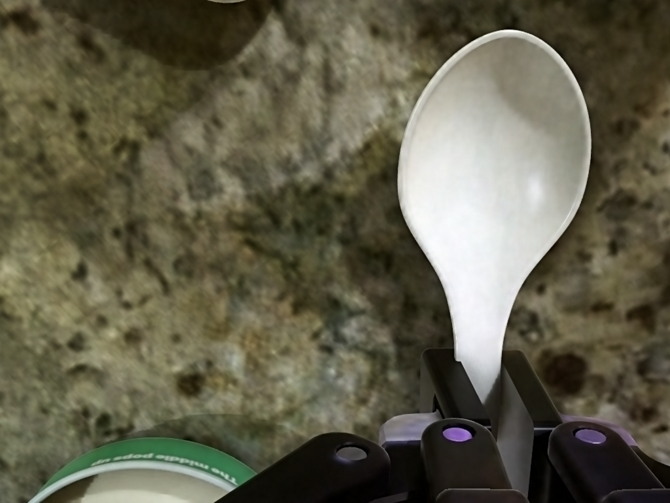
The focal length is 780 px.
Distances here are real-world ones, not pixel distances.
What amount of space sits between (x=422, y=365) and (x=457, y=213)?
0.034 meters

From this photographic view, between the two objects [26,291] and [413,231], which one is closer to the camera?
[413,231]

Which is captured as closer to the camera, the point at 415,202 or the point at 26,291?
the point at 415,202

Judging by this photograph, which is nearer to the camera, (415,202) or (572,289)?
(415,202)

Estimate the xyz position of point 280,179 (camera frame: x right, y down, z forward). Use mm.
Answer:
(-12, -16, 172)

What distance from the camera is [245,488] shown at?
109 millimetres

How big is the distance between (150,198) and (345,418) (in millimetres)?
69

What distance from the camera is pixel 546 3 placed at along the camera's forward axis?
163 millimetres

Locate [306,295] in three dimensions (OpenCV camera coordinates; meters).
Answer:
(-0.007, 0.010, 0.179)

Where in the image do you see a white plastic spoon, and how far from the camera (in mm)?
(467,151), 156 mm

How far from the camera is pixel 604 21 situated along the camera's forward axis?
0.538 ft

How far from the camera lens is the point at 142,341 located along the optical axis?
18.1cm

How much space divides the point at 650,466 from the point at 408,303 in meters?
0.066

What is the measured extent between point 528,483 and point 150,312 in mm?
92

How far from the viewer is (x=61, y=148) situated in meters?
0.170

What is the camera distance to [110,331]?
0.592 feet

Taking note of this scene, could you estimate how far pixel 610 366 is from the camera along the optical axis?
7.23 inches

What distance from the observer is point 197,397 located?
0.185 meters
